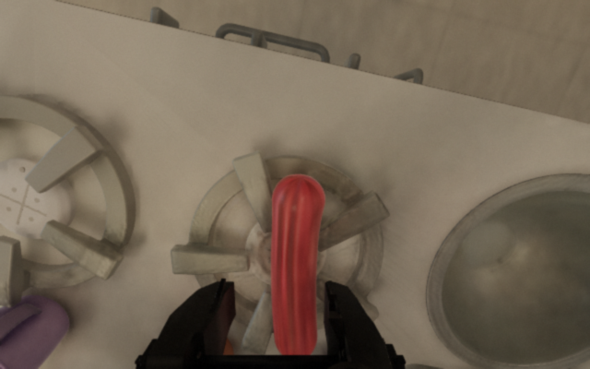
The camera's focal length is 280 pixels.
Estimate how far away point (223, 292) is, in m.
0.126
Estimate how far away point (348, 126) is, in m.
0.171
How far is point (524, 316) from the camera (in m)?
0.240
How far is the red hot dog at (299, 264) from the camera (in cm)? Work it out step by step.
Real size ≈ 2.6 cm
Endpoints: (271, 264), (316, 265)
Apparent size = √((316 - 271)² + (265 - 264)²) = 45 px
Distance from the camera = focal length · real size / apparent size = 280 · 2.6 / 45 = 16.2 cm
